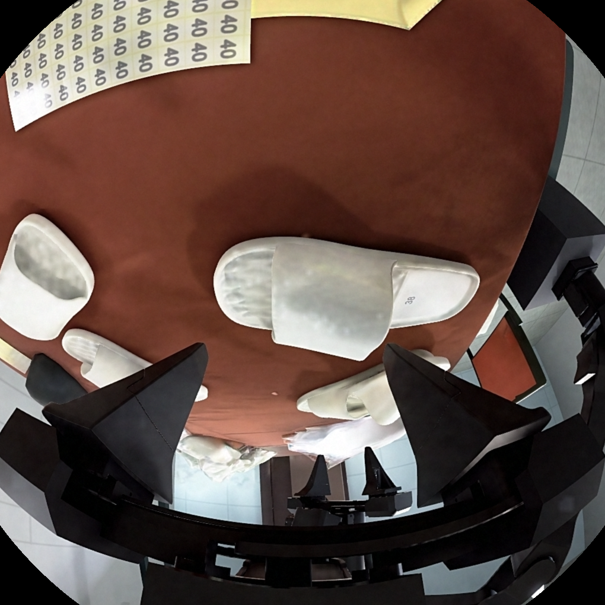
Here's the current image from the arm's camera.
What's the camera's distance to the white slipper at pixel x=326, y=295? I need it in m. 0.145
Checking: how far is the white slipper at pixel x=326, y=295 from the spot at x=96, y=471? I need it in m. 0.134
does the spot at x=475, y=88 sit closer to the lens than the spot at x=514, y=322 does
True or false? True.
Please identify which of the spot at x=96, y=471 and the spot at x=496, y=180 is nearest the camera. spot at x=96, y=471
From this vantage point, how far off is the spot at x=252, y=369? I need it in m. 0.324
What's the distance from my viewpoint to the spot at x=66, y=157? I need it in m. 0.096
